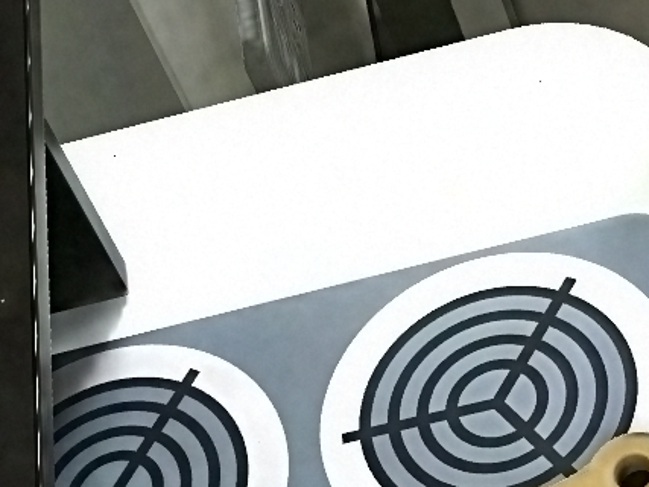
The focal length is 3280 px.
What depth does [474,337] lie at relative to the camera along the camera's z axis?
105.5 centimetres

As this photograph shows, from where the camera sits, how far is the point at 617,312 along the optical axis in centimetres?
104.4

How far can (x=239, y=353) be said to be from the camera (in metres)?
1.079

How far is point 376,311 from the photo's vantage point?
3.520 feet

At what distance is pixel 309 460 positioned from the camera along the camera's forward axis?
1045 mm

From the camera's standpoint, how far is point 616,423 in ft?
3.343

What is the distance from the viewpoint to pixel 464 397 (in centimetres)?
104.2

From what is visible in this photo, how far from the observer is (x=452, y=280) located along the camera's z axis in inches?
42.17

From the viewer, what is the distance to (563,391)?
1032 millimetres
